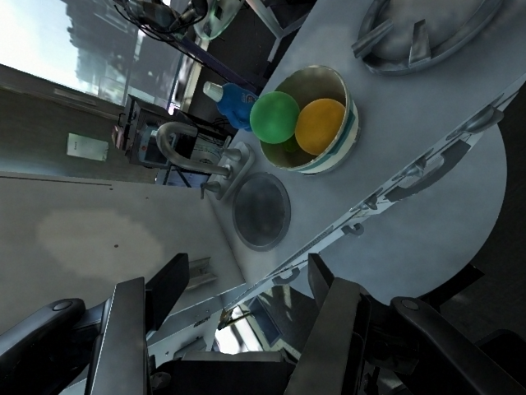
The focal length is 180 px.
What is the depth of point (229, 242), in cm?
42.8
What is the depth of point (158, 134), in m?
0.315
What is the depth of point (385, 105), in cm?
22.9
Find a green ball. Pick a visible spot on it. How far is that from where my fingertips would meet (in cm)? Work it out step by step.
Where the fingertips would meet: at (249, 259), depth ≈ 12.9 cm
Green ball: at (272, 108), depth ≈ 19.8 cm
Ahead = object depth - fingertip depth = 19.8 - 12.9 = 6.9 cm
Right of the fingertips ≈ 2.0 cm
Down from the fingertips ≈ -14.5 cm
Total distance = √(ahead² + right² + down²) = √(6.9² + 2.0² + (-14.5)²) = 16.2 cm
